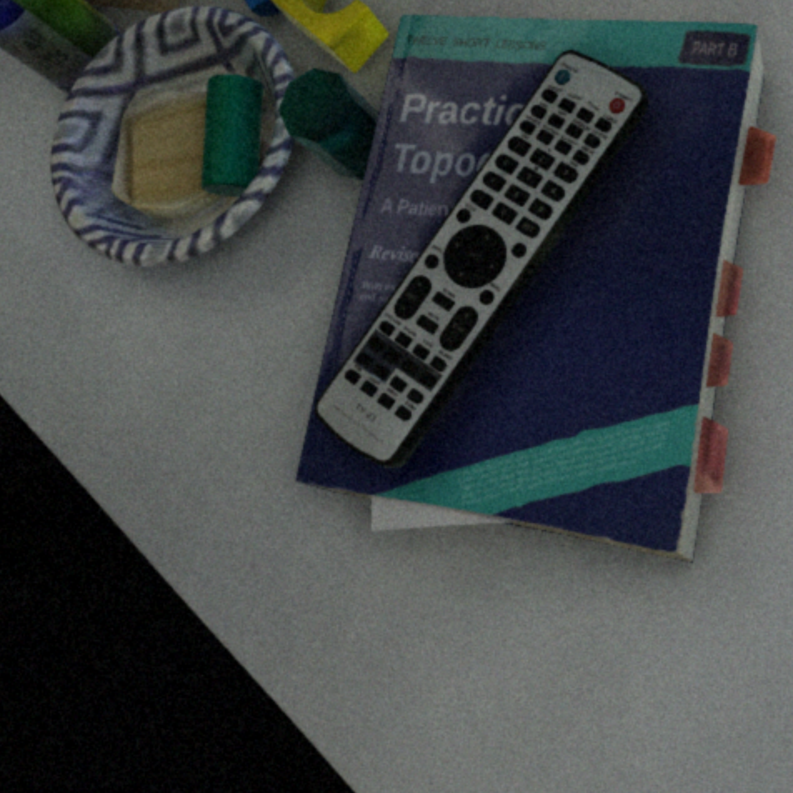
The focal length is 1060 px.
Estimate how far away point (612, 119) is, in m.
0.470
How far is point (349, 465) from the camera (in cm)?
48.8
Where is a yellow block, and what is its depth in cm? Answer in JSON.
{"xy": [350, 42], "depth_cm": 56.9}
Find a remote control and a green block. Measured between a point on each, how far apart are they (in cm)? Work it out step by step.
Remote control: pixel (542, 167), depth ~ 47.2 cm
Green block: pixel (242, 94), depth ~ 56.9 cm
Gap across the image ~ 17.0 cm
Depth gap = 56.9 - 47.2 = 9.7 cm
Distance = sqrt(gap across the image**2 + depth gap**2) = sqrt(17.0**2 + 9.7**2) = 19.6 cm
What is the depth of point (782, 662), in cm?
45.8
